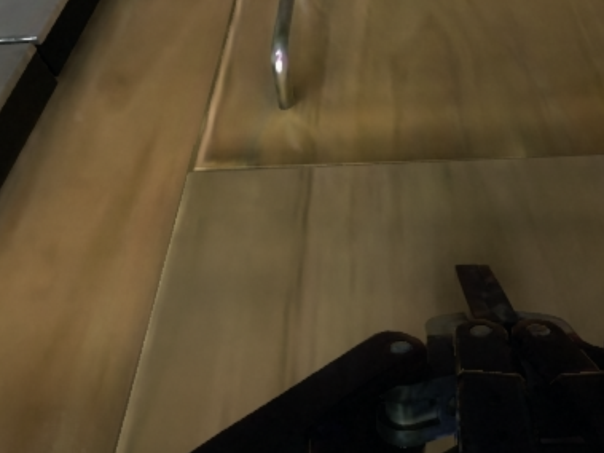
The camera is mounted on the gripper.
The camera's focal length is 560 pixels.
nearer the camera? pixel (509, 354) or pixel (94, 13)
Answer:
Pixel (509, 354), by the look of it.
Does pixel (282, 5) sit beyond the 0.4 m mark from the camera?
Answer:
No.
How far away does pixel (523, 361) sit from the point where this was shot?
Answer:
Somewhere near 0.114 m.
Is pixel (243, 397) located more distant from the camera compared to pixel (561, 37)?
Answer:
No.
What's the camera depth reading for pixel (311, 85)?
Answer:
Estimated at 0.259 m.
